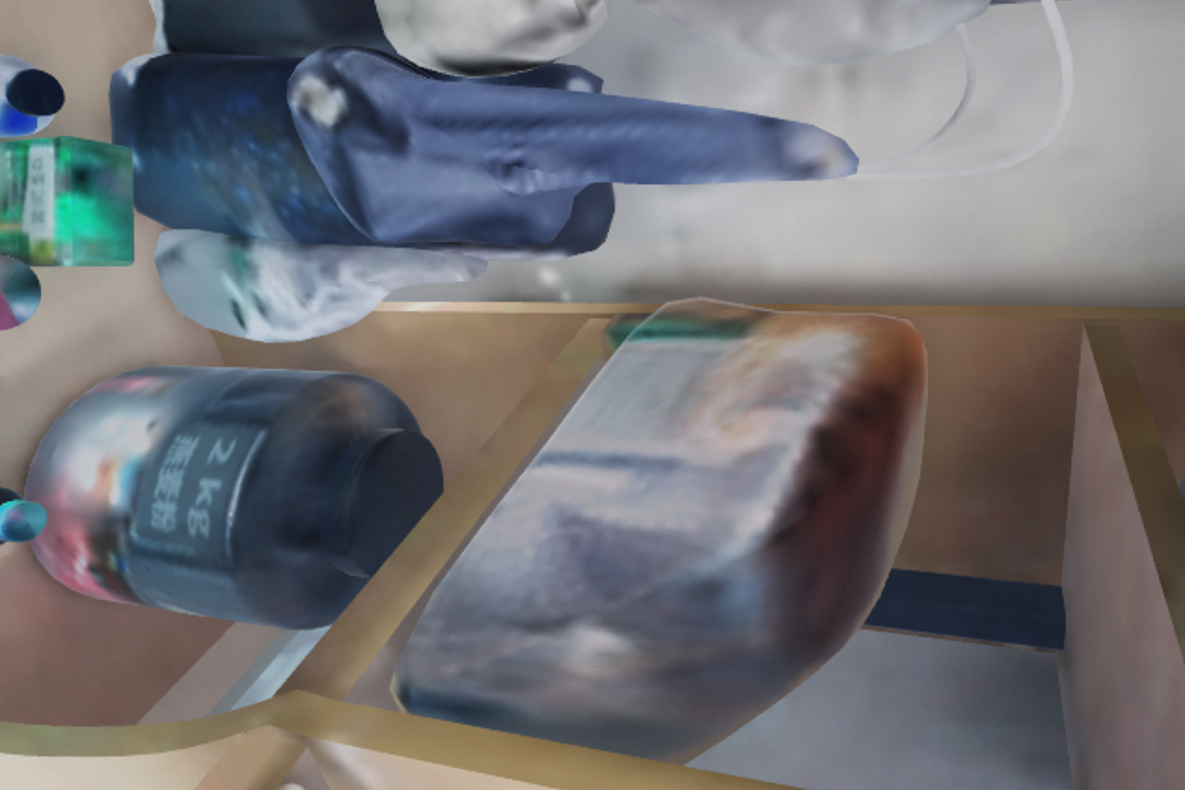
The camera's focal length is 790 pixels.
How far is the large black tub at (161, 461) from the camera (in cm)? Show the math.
Real size ≈ 19.6 cm
Opposite edges: (198, 614), (238, 367)
Size in pixels = √((238 − 198)² + (614 − 367)²) = 250 px
Distance = focal length × real size / size in pixels = 790 × 19.6 / 250 = 61.9 cm
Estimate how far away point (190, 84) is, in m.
0.61
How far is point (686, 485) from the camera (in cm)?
42.7
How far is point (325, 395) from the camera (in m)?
0.63
